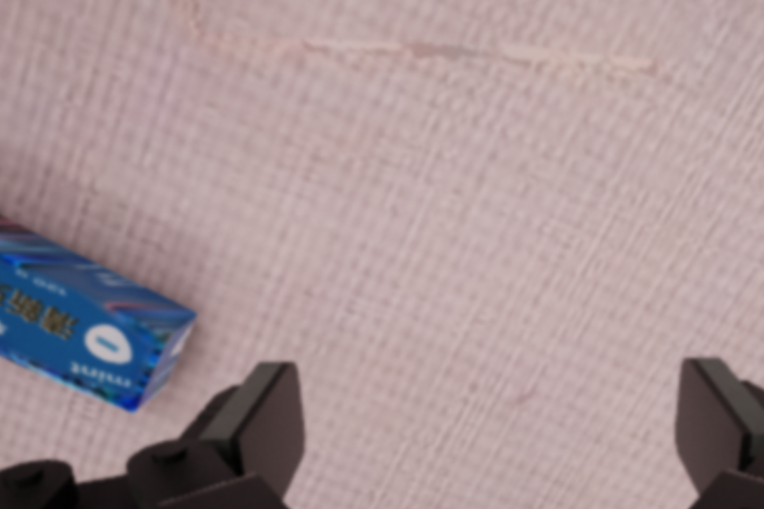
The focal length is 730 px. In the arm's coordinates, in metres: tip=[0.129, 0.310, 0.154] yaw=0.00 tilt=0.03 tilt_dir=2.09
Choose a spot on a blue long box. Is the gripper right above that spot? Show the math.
Blue long box: at (13, 294)
Going straight down, the gripper lands at: (492, 220)
Gap right in the image ≈ -0.230 m
Gap up in the image ≈ -0.026 m
Image right, in the arm's axes = (cos(yaw), sin(yaw)) = (cos(0.00), sin(0.00)) = (1.000, 0.000)
Image up, in the arm's axes = (-sin(yaw), cos(yaw)) = (0.000, 1.000)
Move = gap right × image right + gap up × image up = -0.230 × (1.000, 0.000) + (-0.026) × (0.000, 1.000) = (-0.230, -0.026) m
Target = tip + move = (0.129, 0.310) + (-0.230, -0.026) = (-0.101, 0.284) m
Distance to move = √((-0.230)² + (-0.026)²) = 0.231 m
Lined up (within 0.02 m)? 0.231 ≥ 0.02, so no
